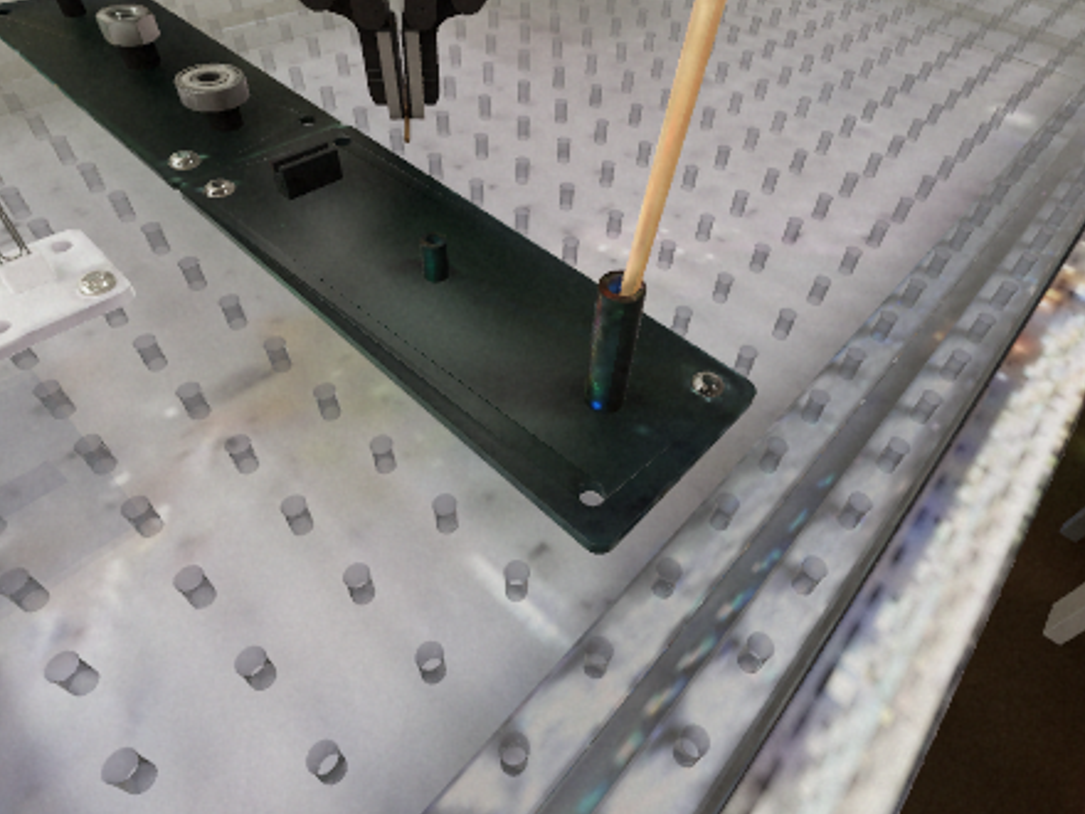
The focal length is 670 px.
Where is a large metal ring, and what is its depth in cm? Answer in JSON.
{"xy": [203, 90], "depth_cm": 24.5}
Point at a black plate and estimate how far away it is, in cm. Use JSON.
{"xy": [524, 361], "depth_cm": 19.0}
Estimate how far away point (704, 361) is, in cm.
19.6
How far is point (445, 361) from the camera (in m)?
0.188
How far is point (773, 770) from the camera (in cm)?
15.3
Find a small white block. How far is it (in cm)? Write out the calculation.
Position in the image: (20, 292)
Endpoints: (19, 259), (54, 337)
Size in the image = √((54 - 19)² + (337 - 259)²) = 85 px
Real size ≈ 2.4 cm
Depth = focal length × real size / size in the image = 670 × 2.4 / 85 = 18.9 cm
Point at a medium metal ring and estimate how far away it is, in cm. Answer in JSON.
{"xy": [112, 20], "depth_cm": 27.3}
